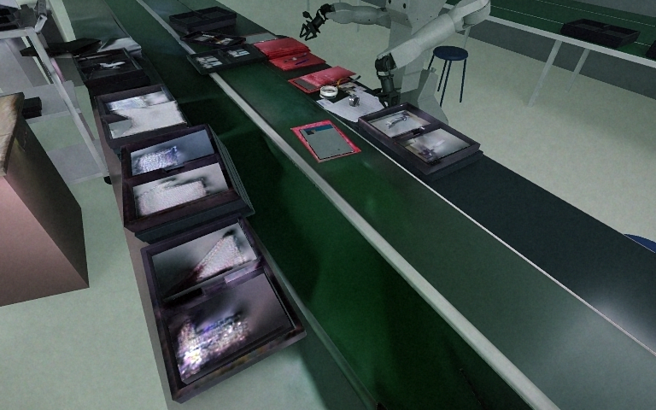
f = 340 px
Pixel column 652, row 314 vs the black tray at column 198, row 38: is the first one nearer the camera?

Yep

Pixel column 252, row 222 vs pixel column 206, row 366: is the first one nearer the camera?

Nope

Pixel column 440, row 38 vs pixel column 454, row 304: is the first one nearer the camera?

Nope

Please report the distance between the lens and pixel column 170, row 73. Answer in metres.

2.02 m

Can you tell how far pixel column 353, row 9 is from the camera? Answer in metres.

2.11 m

